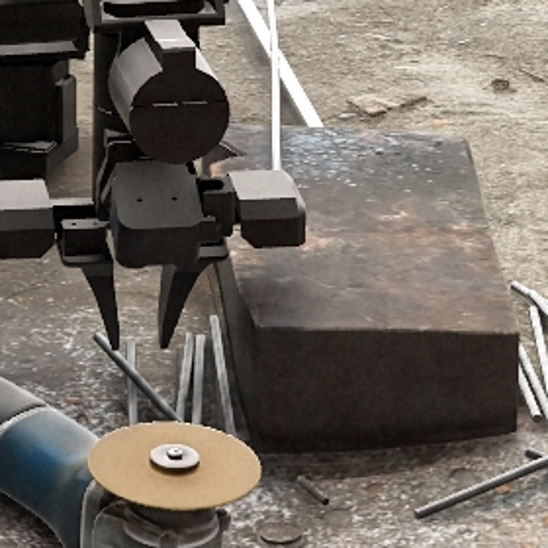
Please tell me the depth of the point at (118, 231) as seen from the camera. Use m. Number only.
2.36
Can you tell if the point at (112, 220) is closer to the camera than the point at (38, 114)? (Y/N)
Y
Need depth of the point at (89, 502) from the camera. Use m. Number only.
2.27
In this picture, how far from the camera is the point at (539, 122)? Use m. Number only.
2.94
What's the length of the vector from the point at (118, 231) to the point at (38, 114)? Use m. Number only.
0.47
